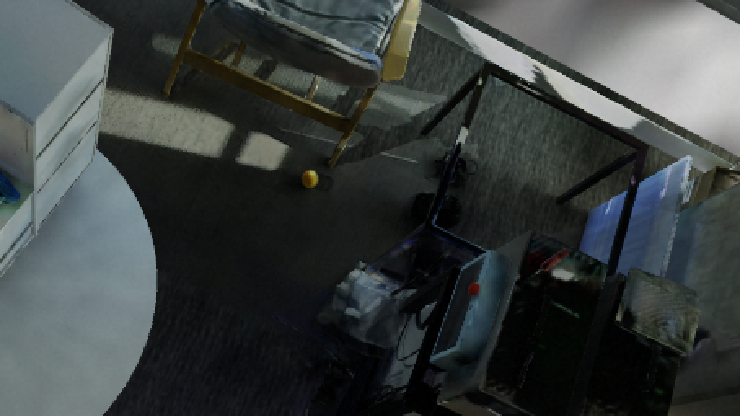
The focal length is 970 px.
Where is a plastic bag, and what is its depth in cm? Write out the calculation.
Pixel: (372, 325)
Opposite edges: (350, 348), (374, 278)
Apparent size = √((374 − 350)² + (348 − 278)²) = 74 px
Real size ≈ 26.5 cm
Distance from the camera = focal length × real size / apparent size = 970 × 26.5 / 74 = 347.4 cm
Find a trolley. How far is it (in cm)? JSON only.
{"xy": [592, 413], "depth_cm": 241.7}
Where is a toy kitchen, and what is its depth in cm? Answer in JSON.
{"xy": [35, 61], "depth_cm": 183.4}
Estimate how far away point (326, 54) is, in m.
2.768
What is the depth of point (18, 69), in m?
1.818
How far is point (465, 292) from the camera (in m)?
2.588
